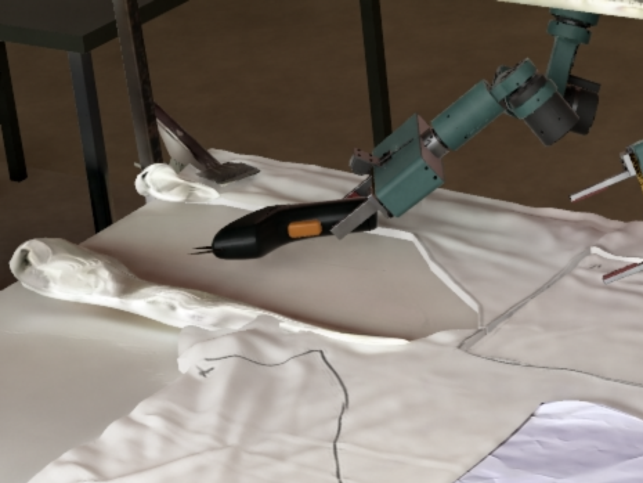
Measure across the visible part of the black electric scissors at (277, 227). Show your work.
Physical span ≈ 5.1 cm
Edge pixels: (271, 206), (283, 244)
Span in pixels = √((283 - 271)² + (244 - 206)²) = 40 px
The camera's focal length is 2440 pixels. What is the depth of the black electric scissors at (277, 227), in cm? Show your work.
Distance = focal length × physical span / span in pixels = 2440 × 5.1 / 40 = 311.1 cm
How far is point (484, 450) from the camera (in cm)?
251.0
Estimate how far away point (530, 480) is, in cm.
243.3
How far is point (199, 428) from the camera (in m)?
2.61
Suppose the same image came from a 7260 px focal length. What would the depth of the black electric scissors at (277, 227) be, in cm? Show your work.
Distance = focal length × physical span / span in pixels = 7260 × 5.1 / 40 = 925.6 cm
